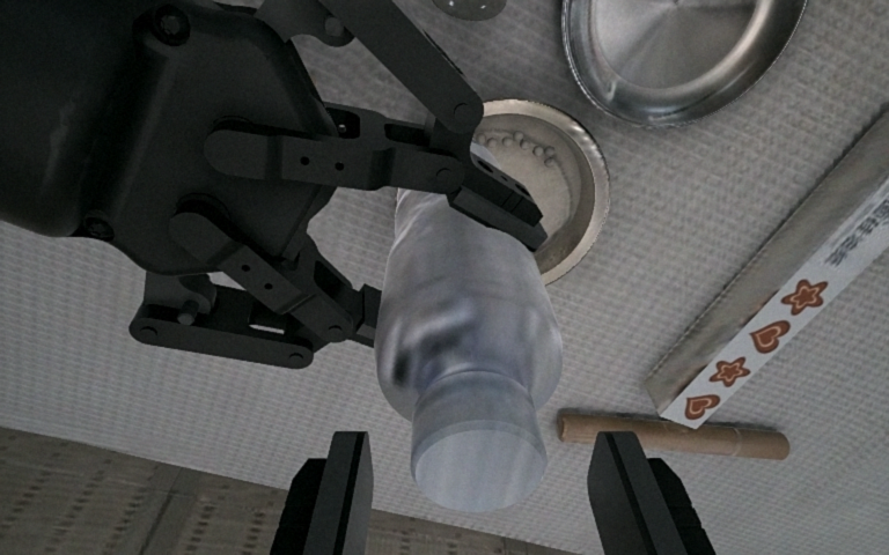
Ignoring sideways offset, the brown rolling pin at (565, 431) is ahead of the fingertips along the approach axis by 24 cm.
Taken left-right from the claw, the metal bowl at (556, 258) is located 7 cm right.
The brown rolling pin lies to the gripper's right.
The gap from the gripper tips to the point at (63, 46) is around 12 cm.
